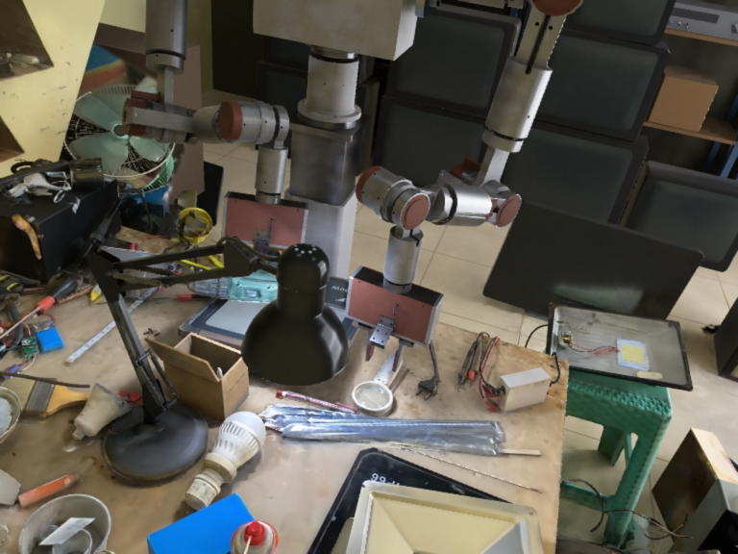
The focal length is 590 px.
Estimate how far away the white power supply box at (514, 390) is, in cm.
113.5
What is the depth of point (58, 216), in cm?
120.0
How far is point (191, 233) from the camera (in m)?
2.658
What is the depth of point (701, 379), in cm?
236.1
